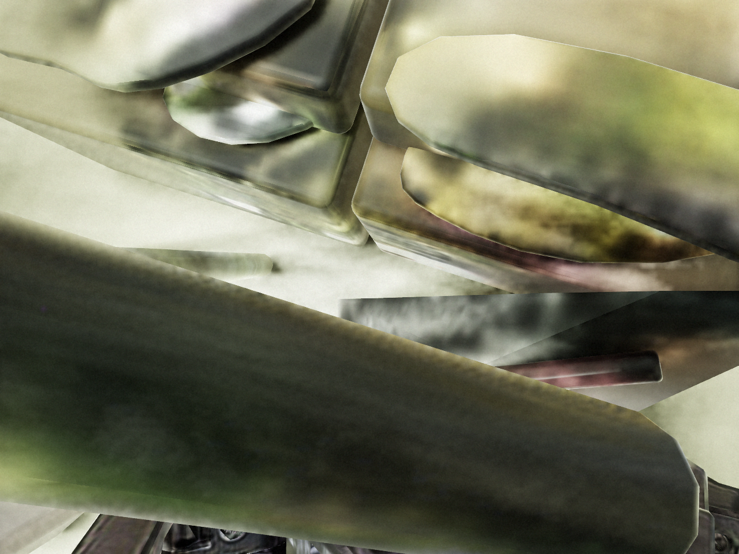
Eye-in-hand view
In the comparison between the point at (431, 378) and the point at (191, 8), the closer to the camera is the point at (431, 378).
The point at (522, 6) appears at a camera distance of 4 inches.
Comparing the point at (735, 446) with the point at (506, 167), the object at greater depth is the point at (735, 446).
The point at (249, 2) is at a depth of 4 inches.
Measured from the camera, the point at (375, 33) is 5 inches away.
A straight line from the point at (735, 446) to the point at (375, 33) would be 8 inches long.
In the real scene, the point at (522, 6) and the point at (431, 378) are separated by 4 inches, point to point.
